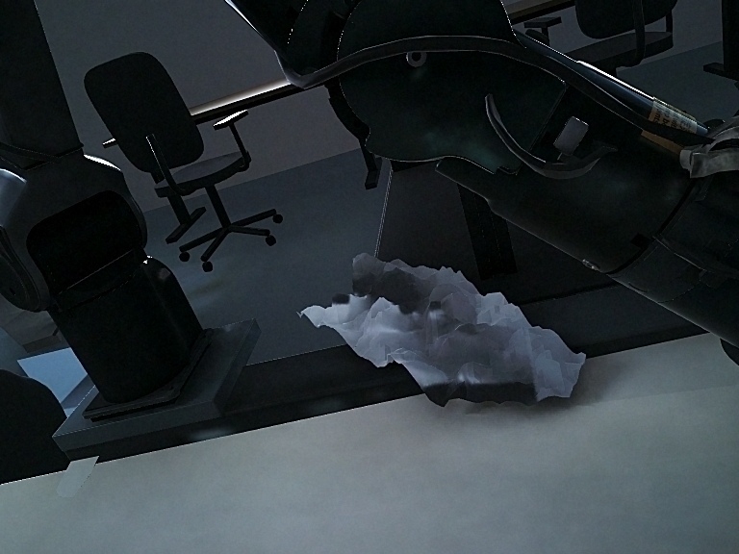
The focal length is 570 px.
(1) Tell me the distance between the camera and pixel (436, 420). A rough figure will do.
Solution: 35 cm.
(2) Is the crumpled grey sheet at (391, 306) more remote from the camera than pixel (552, 64)?
Solution: Yep.
(3) If I'm looking through this camera, how far away is pixel (182, 486)? A rough figure will do.
Solution: 37 cm.
(4) Could you check if pixel (293, 547) is closer to the camera than 47 cm?
Solution: Yep.
(5) Can you tell how far pixel (468, 115) is from the camera? A rough figure will do.
Solution: 17 cm.
(6) For this image, determine the depth of pixel (411, 154). A rough figure will do.
Solution: 17 cm.
(7) How distant is the crumpled grey sheet at (391, 306) from pixel (293, 547)? A rough figure will do.
Solution: 19 cm.
